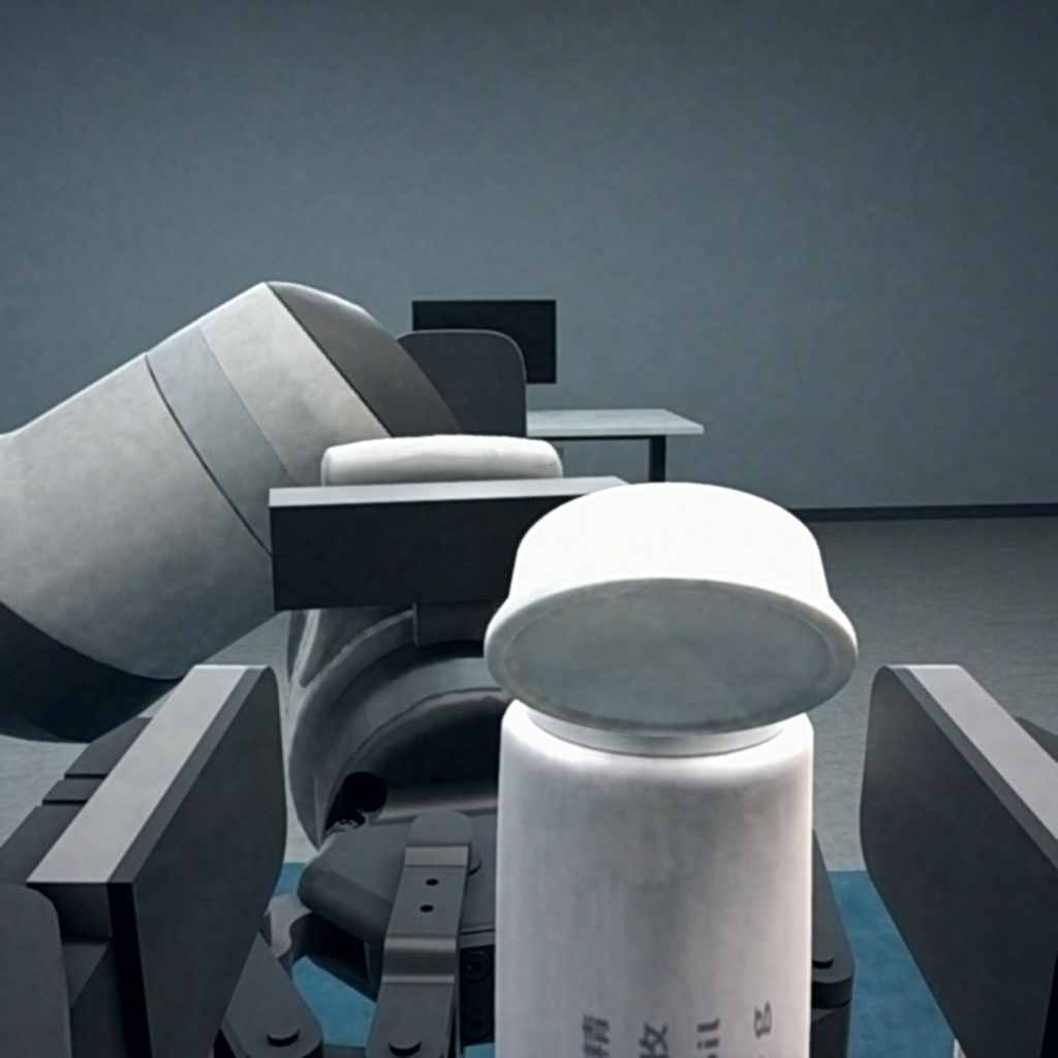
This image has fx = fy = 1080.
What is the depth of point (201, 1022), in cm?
8.1
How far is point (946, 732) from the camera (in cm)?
8.6
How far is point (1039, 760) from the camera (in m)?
0.082
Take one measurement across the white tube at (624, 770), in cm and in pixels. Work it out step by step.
Physical size ≈ 3.4 cm
Opposite edges: (500, 770), (811, 770)
Size in the image = 811 - 500 = 311 px
